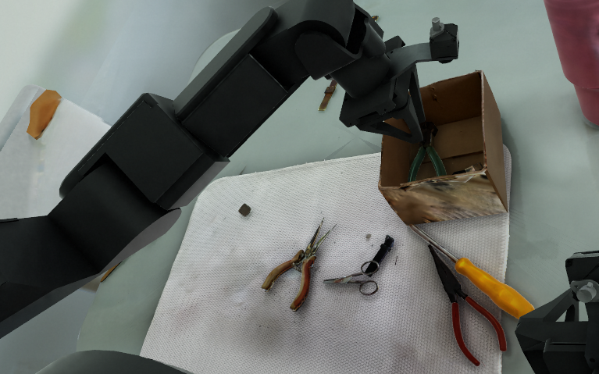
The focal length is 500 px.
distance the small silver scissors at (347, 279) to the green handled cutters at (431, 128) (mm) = 247
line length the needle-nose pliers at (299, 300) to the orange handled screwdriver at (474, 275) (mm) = 247
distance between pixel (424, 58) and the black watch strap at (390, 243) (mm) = 275
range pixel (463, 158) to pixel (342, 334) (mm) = 288
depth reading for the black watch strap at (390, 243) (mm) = 679
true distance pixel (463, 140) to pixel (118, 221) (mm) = 463
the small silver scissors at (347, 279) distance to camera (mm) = 689
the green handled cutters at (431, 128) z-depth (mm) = 721
